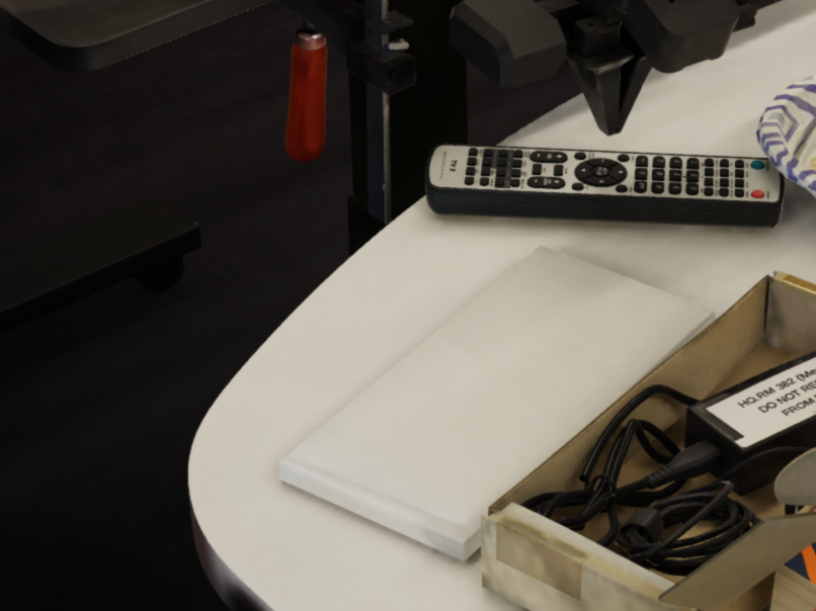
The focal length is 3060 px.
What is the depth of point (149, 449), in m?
2.794
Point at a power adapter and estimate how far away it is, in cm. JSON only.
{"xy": [803, 410], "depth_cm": 155.4}
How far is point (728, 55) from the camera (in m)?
1.916
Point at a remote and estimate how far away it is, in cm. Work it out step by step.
Position in the image: (644, 174)
Endpoints: (425, 178), (783, 194)
Span in the image = sqrt((783 - 425)^2 + (194 - 178)^2) = 358 px
Actual span ≈ 20.4 cm
Depth = focal length * actual span / span in the image = 3060 * 20.4 / 358 = 174.4 cm
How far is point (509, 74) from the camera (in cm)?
163.1
